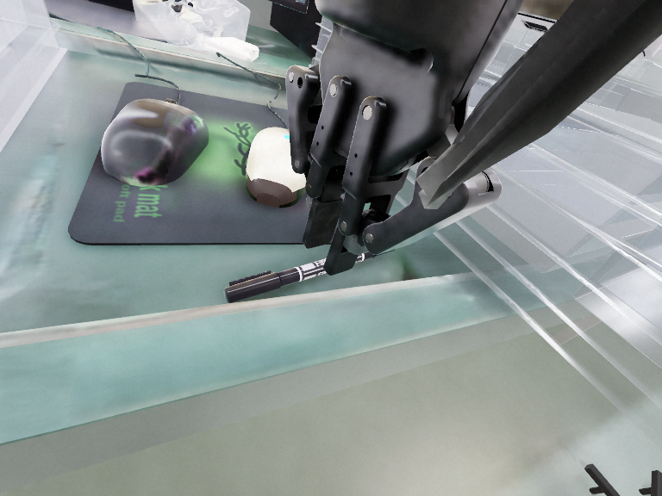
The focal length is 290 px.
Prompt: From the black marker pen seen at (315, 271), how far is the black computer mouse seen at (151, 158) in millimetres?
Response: Around 145 mm

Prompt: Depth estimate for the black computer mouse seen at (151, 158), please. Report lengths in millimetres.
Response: Around 211 mm

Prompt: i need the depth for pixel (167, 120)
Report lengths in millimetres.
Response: Around 227 mm

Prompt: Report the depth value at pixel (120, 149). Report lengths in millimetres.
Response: Around 206 mm

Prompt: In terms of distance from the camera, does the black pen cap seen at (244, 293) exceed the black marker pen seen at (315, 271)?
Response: No

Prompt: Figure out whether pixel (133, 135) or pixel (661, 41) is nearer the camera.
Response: Pixel (661, 41)

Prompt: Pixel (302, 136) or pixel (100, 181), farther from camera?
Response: Pixel (100, 181)

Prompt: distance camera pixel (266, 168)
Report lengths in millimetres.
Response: Around 236 mm

